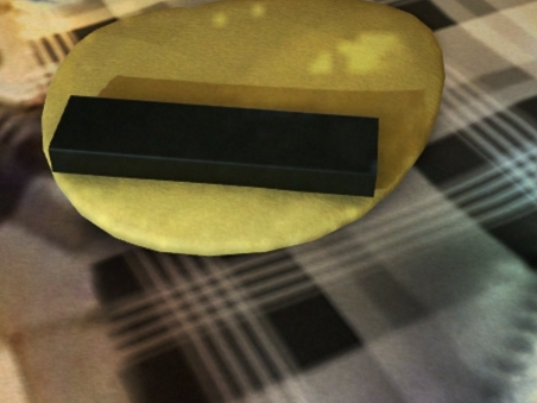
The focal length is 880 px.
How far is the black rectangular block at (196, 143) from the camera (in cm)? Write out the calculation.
Real span ≈ 16.8 cm
Endpoints: (53, 133), (377, 157)
Span in the image = sqrt((377 - 53)^2 + (157 - 133)^2) = 325 px
Distance = focal length * real span / span in the image = 880 * 16.8 / 325 = 45.5 cm
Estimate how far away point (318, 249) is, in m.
0.437
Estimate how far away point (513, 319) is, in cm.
40.0
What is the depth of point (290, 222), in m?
0.441
